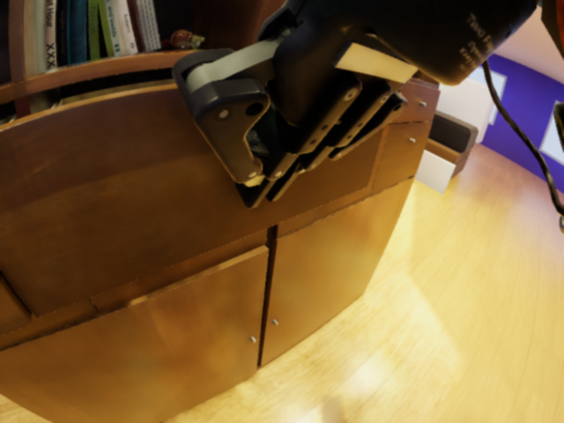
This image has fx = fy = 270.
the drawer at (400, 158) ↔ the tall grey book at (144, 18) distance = 77.2 centimetres.
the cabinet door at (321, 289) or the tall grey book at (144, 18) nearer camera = The tall grey book.
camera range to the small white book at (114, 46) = 30.0 centimetres.
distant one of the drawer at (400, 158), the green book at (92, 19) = The drawer.
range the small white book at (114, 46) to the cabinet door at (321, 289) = 88.6 centimetres.
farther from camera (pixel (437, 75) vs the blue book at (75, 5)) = The blue book at (75, 5).
